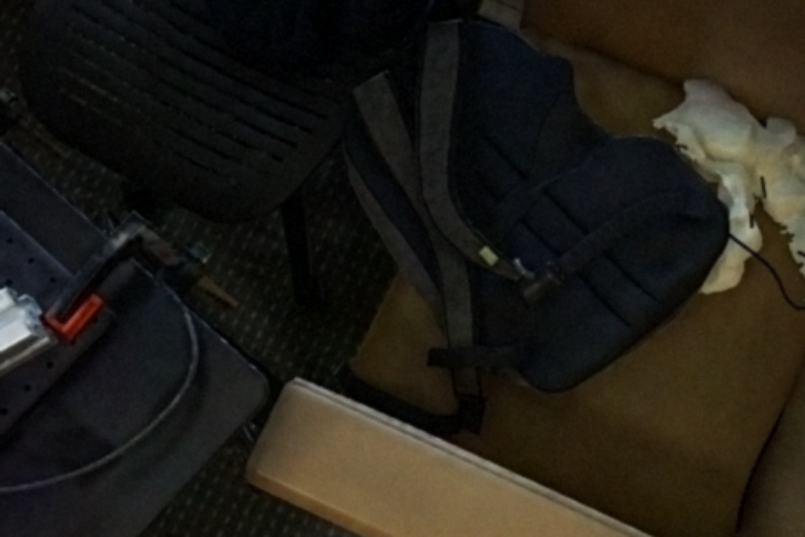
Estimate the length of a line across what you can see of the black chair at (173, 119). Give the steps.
True span ≈ 39.2 cm
Edge pixels: (18, 58), (312, 174)
Span in pixels = √((312 - 18)² + (174 - 58)²) = 316 px
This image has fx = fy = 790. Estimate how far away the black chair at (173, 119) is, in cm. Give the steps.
Depth = focal length × true span / span in pixels = 790 × 39.2 / 316 = 98.0 cm
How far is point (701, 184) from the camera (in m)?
0.849
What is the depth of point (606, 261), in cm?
87.9
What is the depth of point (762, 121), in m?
1.044
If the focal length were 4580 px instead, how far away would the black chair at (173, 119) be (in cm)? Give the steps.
Depth = focal length × true span / span in pixels = 4580 × 39.2 / 316 = 568.2 cm
